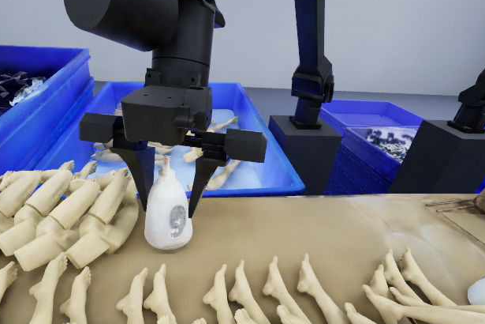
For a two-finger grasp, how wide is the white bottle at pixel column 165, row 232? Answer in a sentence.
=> A grasp on the white bottle at pixel column 165, row 232 requires a jaw opening of about 4.5 cm.
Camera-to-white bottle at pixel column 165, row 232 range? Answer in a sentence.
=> The white bottle at pixel column 165, row 232 appears at a camera distance of 29.1 cm.
